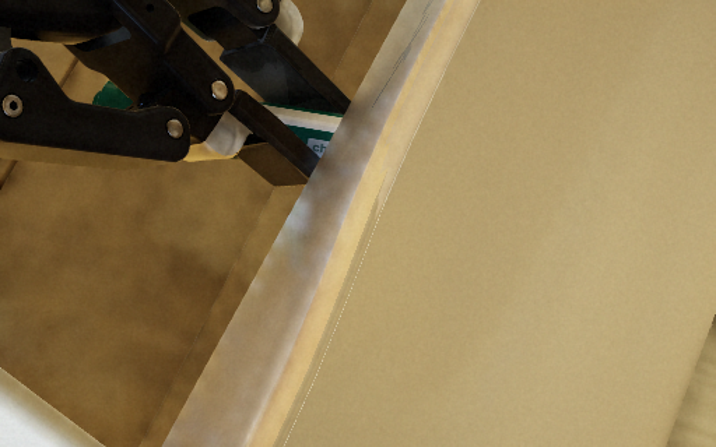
[request] Depth to pixel (101,340), please. Tell me briefly.
[reply] About 55.8 centimeters.
[request] How far does the camera sit from pixel (360,134)? Tell me briefly.
[reply] 33.8 centimeters.
[request] camera to pixel (304,158) distance pls
Tell me briefly.
[reply] It's 42.9 centimeters away.
[request] From the camera's point of view, is pixel (351,439) more than 10 centimeters away?
[reply] yes
[request] Give the depth of pixel (162,187) relative to the camera. Tell me briefly.
[reply] Somewhere near 59.0 centimeters.
[request] How far into the scene is pixel (483,144), counting from the camera? Tell me briefly.
[reply] 27.2 centimeters from the camera.
